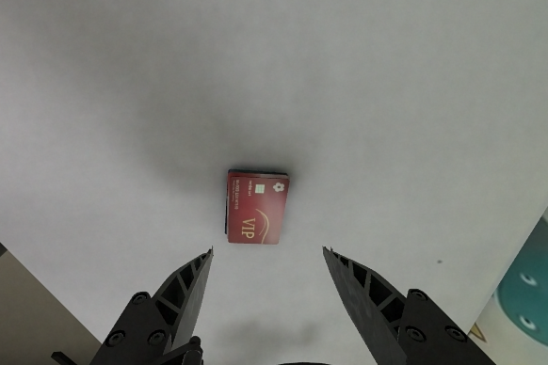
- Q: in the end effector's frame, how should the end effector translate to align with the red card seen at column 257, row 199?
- left: 0.006m / up: 0.009m
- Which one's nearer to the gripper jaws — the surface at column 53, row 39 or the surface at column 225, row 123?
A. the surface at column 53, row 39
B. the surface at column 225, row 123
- B
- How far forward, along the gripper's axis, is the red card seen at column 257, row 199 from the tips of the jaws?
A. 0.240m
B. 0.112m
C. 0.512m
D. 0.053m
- D
